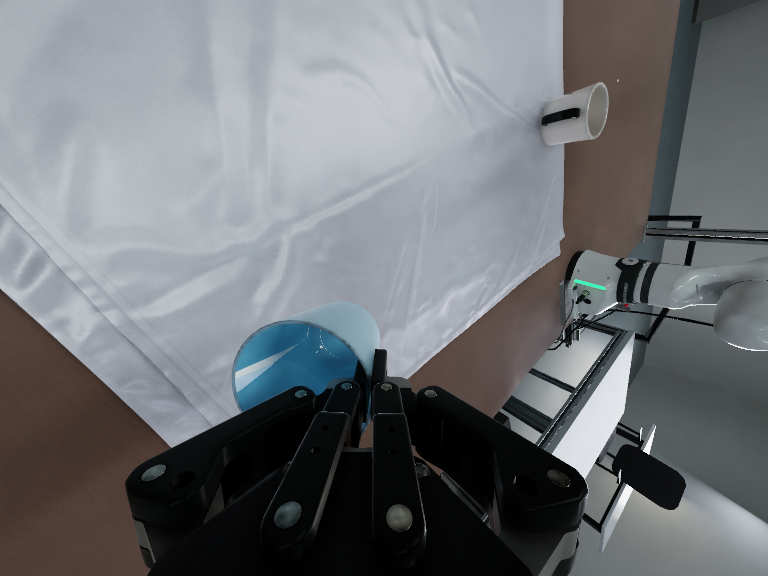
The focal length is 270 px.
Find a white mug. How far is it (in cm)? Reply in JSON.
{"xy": [576, 122], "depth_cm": 51.8}
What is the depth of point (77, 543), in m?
0.282
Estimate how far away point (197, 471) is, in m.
0.076
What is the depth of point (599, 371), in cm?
139.2
